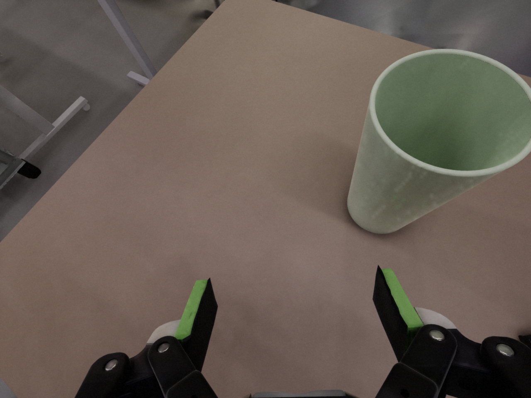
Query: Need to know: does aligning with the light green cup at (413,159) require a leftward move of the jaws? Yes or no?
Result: no
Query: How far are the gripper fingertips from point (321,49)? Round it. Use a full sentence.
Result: From the end effector fingertips to point (321,49) it is 14 inches.
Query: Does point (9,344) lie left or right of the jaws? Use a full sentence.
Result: In this image, point (9,344) sits on the gripper's left.
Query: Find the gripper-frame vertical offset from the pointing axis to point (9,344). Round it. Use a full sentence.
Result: To bring the jaws onto point (9,344) vertically in the wrist view, the gripper should travel 6 inches down.
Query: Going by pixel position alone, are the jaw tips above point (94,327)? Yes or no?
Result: Yes.
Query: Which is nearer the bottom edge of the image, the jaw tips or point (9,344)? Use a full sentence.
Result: Point (9,344) is nearer the bottom of the image than the jaw tips.
